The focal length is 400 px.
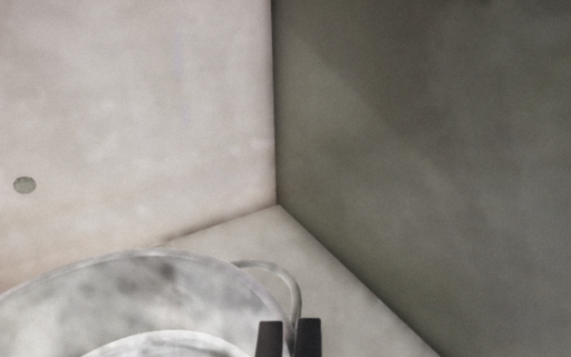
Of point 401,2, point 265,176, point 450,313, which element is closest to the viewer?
point 401,2

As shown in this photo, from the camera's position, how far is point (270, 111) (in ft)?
0.97

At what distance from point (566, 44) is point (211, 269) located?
0.454ft

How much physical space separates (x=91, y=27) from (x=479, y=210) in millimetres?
211

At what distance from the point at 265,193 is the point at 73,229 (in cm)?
13.8

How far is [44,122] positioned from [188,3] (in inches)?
4.11

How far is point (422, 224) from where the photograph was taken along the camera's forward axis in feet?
0.63

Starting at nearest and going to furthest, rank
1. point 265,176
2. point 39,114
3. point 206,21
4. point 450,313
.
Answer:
1. point 450,313
2. point 39,114
3. point 206,21
4. point 265,176

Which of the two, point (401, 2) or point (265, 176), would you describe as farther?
point (265, 176)

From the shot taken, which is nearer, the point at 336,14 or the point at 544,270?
the point at 544,270

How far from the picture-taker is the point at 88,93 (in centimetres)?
22.9

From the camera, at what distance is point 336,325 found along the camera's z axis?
0.22 metres

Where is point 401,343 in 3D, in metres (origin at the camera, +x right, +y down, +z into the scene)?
(0.062, 0.089, 0.213)

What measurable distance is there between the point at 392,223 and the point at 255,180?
133 millimetres

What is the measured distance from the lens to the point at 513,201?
0.15 metres

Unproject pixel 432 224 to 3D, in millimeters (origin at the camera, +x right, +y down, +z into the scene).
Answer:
(69, 21, 187)

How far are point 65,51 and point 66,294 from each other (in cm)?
13.0

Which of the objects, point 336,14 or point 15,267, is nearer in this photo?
point 336,14

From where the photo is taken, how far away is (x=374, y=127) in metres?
0.20

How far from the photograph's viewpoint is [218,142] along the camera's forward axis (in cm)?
28.5

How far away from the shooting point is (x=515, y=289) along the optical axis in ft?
0.51

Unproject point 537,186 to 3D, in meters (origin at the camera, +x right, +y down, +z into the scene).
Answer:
(0.088, 0.003, 0.139)

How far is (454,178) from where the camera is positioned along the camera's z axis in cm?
16.9
